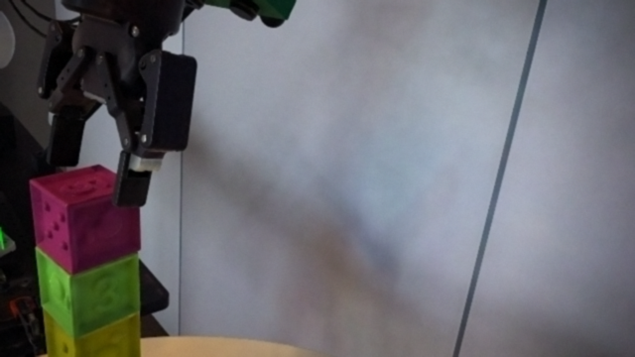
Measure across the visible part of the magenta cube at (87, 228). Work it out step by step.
True size ≈ 7.6 cm
Endpoints: (75, 169), (96, 266)
Apparent size = √((96 − 75)² + (266 − 169)²) = 99 px
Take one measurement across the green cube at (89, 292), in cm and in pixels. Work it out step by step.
True size ≈ 7.5 cm
Endpoints: (39, 292), (139, 292)
Apparent size = 139 − 39 = 100 px
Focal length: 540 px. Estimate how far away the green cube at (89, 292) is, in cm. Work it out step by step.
Distance = focal length × true size / apparent size = 540 × 7.5 / 100 = 40.5 cm
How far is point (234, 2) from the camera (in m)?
0.39
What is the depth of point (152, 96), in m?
0.32
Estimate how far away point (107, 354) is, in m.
0.42
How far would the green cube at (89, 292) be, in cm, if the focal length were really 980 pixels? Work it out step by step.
Distance = focal length × true size / apparent size = 980 × 7.5 / 100 = 73.5 cm
